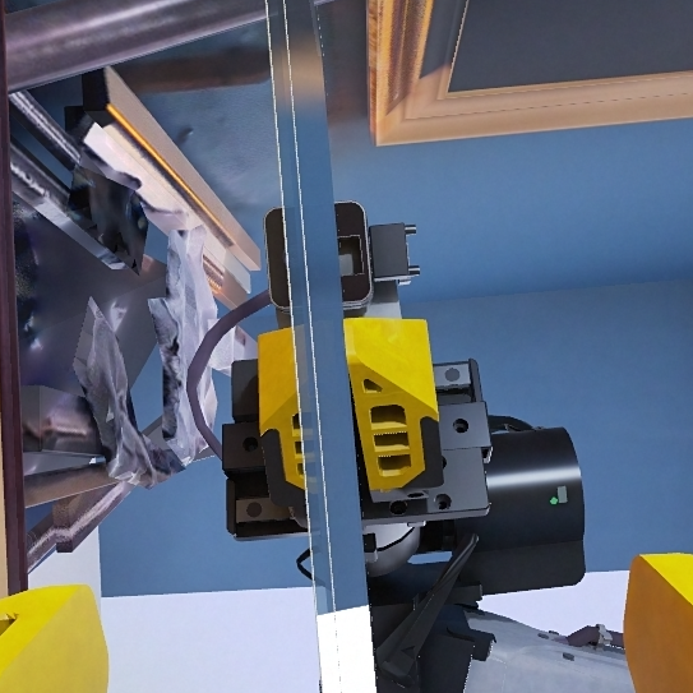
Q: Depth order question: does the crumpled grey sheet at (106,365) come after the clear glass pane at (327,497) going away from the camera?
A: yes
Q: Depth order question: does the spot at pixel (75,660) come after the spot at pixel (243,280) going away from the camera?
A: no
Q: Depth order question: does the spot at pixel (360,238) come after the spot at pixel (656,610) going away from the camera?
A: yes
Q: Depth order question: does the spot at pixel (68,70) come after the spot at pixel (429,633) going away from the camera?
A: yes
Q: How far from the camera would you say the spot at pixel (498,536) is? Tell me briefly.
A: Estimated at 39.7 cm.
